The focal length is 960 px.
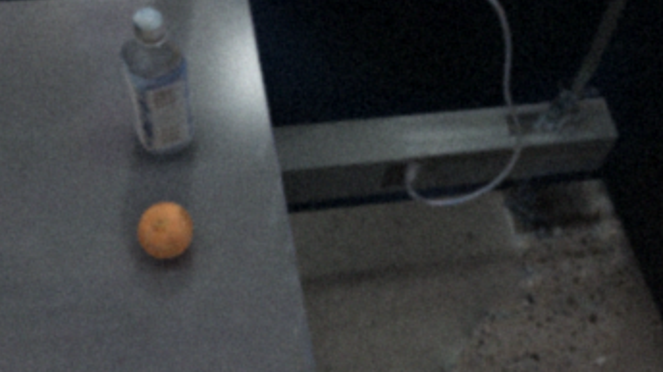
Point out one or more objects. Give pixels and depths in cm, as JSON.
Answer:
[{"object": "plastic bottle", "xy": [159, 78], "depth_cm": 99.6}, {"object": "orange", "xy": [174, 230], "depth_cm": 101.2}]

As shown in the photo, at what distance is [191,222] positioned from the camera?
3.402 ft

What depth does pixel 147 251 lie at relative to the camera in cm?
102.8

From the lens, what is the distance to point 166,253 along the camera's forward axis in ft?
3.35

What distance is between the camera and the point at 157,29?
37.78 inches

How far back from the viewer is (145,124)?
1.06m
